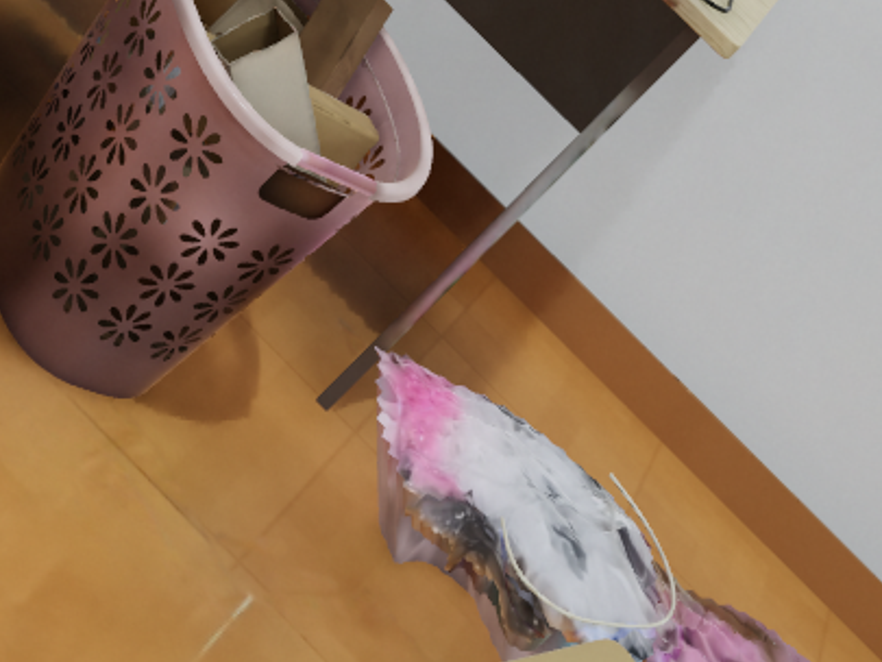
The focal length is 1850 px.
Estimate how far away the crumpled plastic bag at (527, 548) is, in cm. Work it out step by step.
Physical size ≈ 41.4 cm
Edge pixels: (377, 453), (655, 629)
Size in pixels = √((655 − 377)² + (629 − 453)²) = 329 px
Distance from the camera = focal length × physical size / size in pixels = 1850 × 41.4 / 329 = 232.8 cm
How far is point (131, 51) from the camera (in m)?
2.14
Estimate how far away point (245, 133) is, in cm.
195.5
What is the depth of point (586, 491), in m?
2.46
